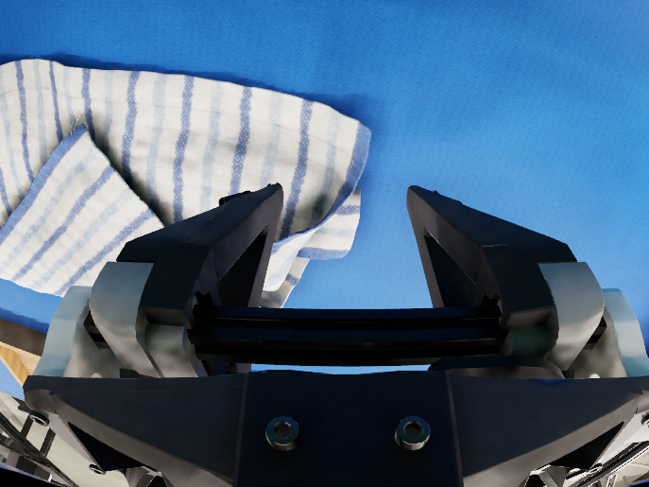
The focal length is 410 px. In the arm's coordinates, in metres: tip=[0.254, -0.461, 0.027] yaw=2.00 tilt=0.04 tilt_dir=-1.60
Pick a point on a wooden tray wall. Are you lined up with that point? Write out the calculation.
Wooden tray wall: at (23, 344)
Spot straight below the gripper: (346, 181)
Error right in the picture ≈ -0.294 m
Error up in the picture ≈ -0.168 m
Picture right, in the arm's axes = (cos(yaw), sin(yaw)) = (cos(2.00), sin(2.00)) = (-0.416, 0.909)
Picture up, in the arm's axes = (-sin(yaw), cos(yaw)) = (-0.909, -0.416)
Move = error right × picture right + error up × picture up = -0.294 × (-0.416, 0.909) + (-0.168) × (-0.909, -0.416) = (0.275, -0.197) m
Goal = tip + move = (0.254, -0.461) + (0.275, -0.197) = (0.529, -0.658) m
Length of the move = √(0.275² + (-0.197)²) = 0.338 m
Lined up (within 0.02 m)? 0.338 ≥ 0.02, so no
